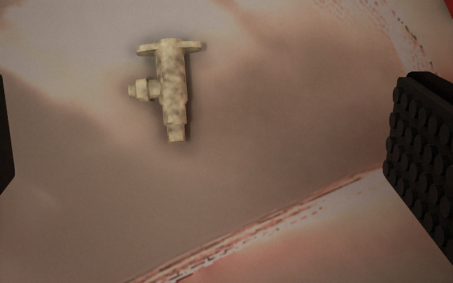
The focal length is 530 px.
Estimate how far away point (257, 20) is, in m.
0.272
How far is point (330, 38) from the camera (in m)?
0.273
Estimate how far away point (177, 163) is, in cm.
26.1
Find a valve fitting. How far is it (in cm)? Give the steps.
Pixel: (175, 80)
Endpoints: (134, 83), (186, 92)
Span in pixels = sqrt((186 - 134)**2 + (92 - 83)**2) = 53 px
Physical span ~ 2.5 cm
Distance = focal length * physical span / span in pixels = 530 * 2.5 / 53 = 25.0 cm
